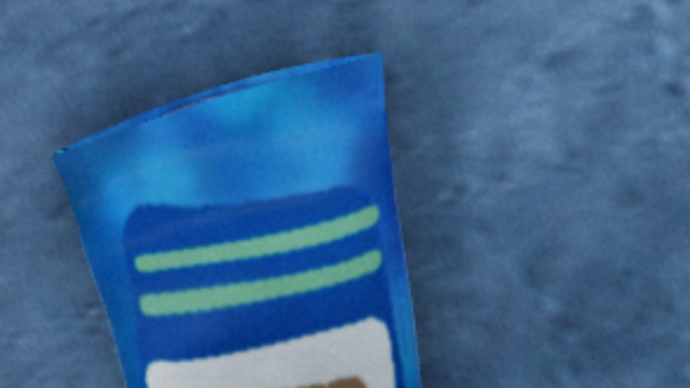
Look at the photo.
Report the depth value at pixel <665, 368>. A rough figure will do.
20 cm
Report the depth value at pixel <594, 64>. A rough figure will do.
19 cm
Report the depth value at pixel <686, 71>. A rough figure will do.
20 cm
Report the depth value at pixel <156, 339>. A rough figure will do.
18 cm
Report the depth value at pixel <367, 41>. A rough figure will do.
19 cm
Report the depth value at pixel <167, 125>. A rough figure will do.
17 cm
